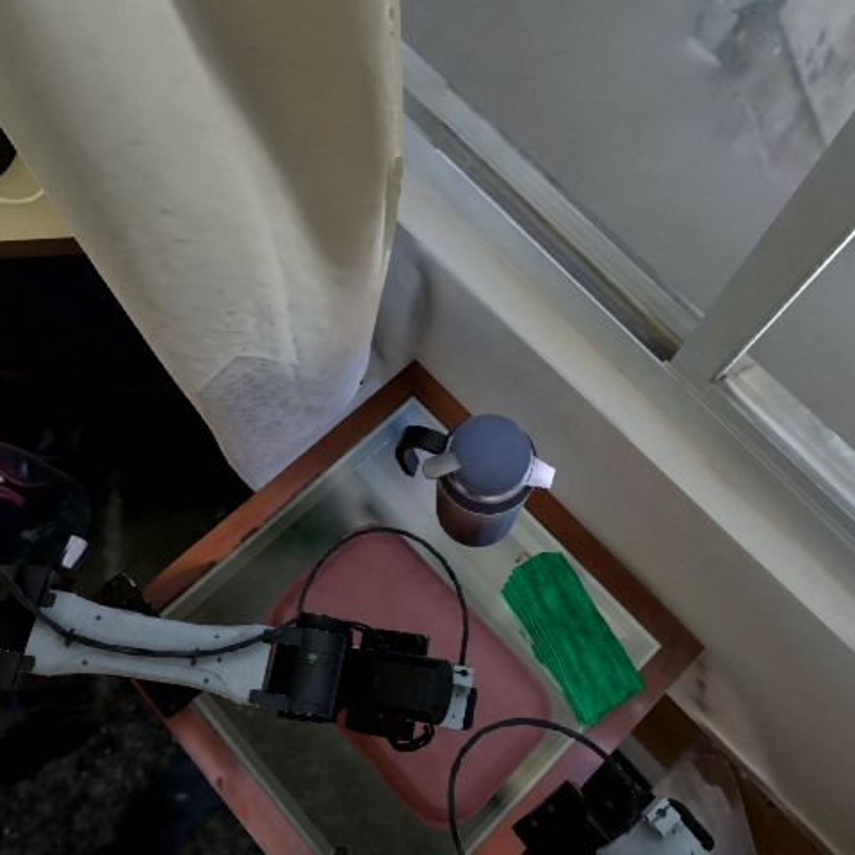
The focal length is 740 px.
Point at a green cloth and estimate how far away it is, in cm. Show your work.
Pixel: (570, 651)
Endpoints: (534, 654), (599, 612)
Size in the image = sqrt((599 - 534)**2 + (654 - 612)**2) = 77 px
True size ~ 10.7 cm
Depth = focal length * true size / size in the image = 740 * 10.7 / 77 = 102.8 cm
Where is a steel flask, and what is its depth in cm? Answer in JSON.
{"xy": [465, 528], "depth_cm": 95.4}
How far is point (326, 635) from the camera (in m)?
0.626
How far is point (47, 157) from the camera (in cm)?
44.9
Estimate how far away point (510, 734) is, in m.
0.952
